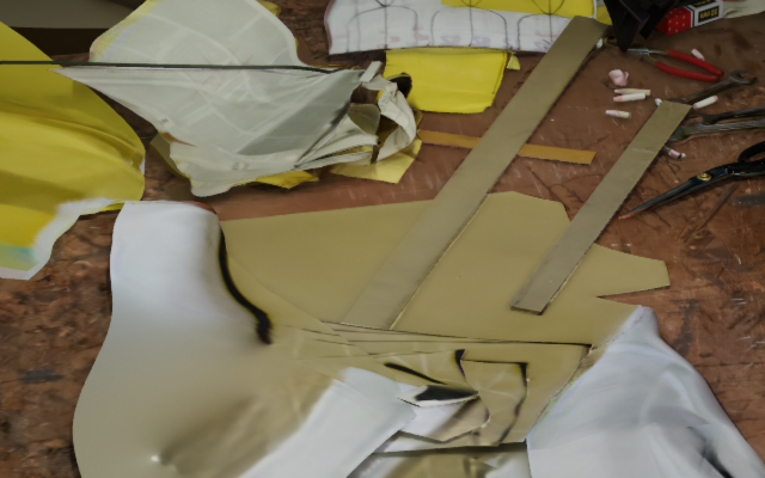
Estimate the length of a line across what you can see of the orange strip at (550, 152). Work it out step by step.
Physical size: about 9.0 cm
Opposite edges: (521, 149), (595, 158)
Apparent size = sqrt((595 - 521)^2 + (158 - 149)^2) = 75 px
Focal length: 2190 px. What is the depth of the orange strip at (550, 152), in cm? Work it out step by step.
Depth = focal length * physical size / apparent size = 2190 * 9.0 / 75 = 262.8 cm
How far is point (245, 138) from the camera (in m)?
2.60
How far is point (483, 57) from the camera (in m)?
2.81
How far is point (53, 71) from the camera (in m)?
2.61
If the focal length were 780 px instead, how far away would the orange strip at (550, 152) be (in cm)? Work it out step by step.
Depth = focal length * physical size / apparent size = 780 * 9.0 / 75 = 93.6 cm
